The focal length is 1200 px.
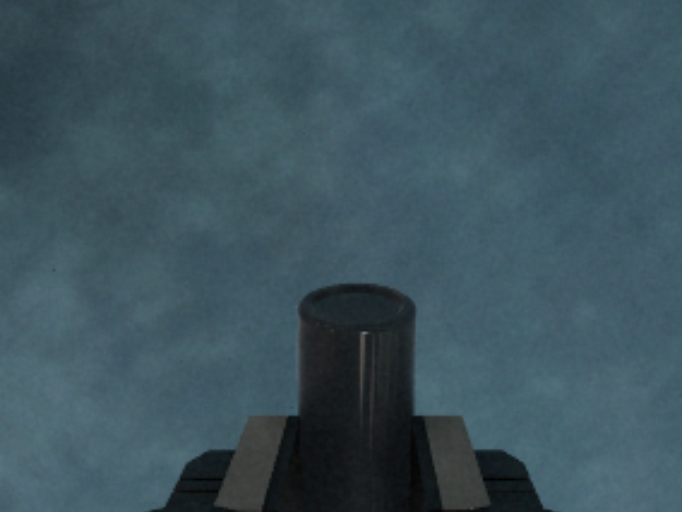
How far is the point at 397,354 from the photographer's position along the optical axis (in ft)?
0.48

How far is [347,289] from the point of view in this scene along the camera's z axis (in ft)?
0.51

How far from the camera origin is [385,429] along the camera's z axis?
0.15 metres

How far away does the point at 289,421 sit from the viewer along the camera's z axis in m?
0.15

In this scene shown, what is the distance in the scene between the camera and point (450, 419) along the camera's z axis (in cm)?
15.2

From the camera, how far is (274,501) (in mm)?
123

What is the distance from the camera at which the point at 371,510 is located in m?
0.15

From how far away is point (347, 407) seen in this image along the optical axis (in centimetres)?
14.8
